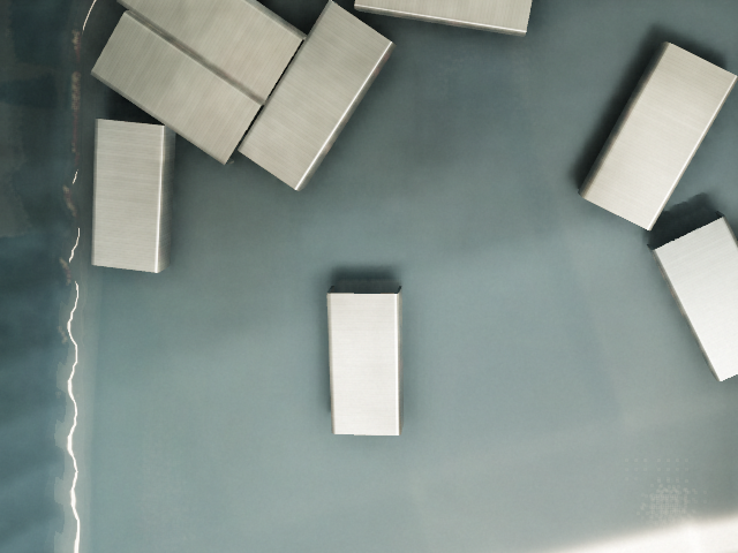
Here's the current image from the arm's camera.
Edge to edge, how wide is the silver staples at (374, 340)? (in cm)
1.3 cm
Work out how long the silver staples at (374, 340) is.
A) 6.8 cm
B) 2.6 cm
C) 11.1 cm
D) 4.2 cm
B) 2.6 cm
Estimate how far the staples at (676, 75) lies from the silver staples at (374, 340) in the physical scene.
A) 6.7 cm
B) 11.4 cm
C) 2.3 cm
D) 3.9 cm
A) 6.7 cm
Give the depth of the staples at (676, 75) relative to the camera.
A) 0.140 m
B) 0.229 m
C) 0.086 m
A) 0.140 m
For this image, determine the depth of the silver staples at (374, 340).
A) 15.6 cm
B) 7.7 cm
A) 15.6 cm
